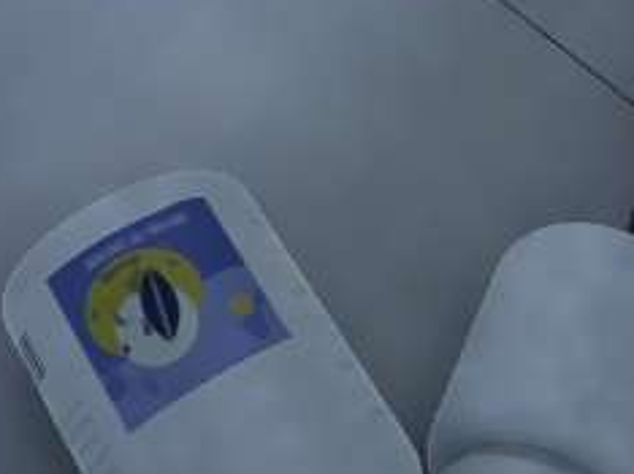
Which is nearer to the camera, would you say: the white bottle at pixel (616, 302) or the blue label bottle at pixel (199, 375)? The blue label bottle.
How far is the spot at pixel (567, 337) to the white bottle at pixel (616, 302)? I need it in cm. 1.7 centimeters.
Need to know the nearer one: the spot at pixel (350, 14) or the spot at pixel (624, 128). The spot at pixel (350, 14).
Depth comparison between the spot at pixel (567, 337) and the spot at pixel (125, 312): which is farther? The spot at pixel (567, 337).
